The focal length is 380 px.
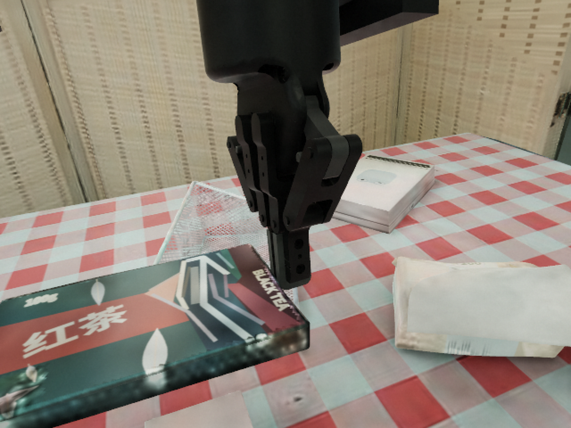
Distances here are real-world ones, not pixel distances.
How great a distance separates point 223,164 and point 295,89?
67.4cm

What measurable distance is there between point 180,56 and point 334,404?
660 millimetres

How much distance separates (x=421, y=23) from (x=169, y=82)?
2.277 ft

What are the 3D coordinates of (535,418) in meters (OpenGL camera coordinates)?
(0.182, -0.149, -0.276)

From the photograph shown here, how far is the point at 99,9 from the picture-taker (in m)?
0.654

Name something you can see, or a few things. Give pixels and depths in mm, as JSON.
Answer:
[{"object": "tissue pack", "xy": [435, 298], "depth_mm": 323}, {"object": "white wire mesh basket", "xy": [161, 252], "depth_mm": 336}]

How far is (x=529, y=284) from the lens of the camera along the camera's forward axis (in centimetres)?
31.6

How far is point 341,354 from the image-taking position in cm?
33.7

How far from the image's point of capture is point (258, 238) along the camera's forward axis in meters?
0.517

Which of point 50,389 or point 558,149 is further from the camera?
point 558,149

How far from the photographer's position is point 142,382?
169 mm

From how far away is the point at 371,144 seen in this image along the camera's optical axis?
43.84 inches

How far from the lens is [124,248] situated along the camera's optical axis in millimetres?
514

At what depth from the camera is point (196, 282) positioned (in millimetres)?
232

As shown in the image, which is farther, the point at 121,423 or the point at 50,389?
the point at 121,423

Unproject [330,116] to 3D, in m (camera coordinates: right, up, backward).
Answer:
(0.110, 0.239, -0.928)

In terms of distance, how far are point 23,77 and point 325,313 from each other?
663 millimetres

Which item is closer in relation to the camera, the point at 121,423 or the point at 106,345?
the point at 106,345
